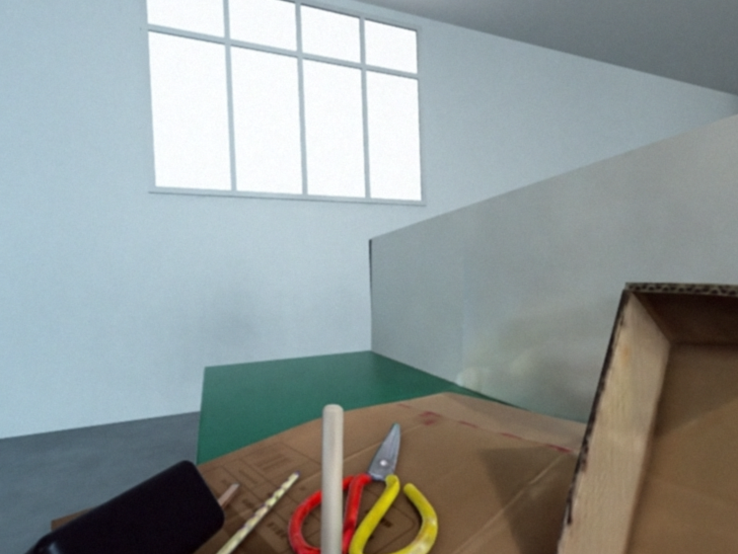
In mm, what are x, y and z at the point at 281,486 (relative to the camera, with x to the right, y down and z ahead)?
(-87, 205, 356)

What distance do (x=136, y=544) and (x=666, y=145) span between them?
0.66 m

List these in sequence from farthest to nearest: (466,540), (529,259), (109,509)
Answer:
(529,259), (466,540), (109,509)

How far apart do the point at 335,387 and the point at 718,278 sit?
2.368 ft

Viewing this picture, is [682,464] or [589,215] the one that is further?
[589,215]

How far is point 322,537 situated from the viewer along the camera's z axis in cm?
8.4

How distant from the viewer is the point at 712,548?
24.7cm

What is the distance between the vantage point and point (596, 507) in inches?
9.99

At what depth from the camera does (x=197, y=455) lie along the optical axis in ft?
1.80

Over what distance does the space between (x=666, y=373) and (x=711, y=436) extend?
0.05 metres

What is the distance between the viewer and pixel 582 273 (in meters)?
0.62

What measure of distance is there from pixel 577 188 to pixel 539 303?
0.20 metres

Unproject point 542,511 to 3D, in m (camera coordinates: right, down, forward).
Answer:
(0.145, 0.201, 0.319)

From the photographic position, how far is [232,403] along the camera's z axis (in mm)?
806

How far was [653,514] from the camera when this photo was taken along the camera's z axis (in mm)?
276

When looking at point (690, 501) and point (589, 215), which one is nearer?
point (690, 501)

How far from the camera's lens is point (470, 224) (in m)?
0.89
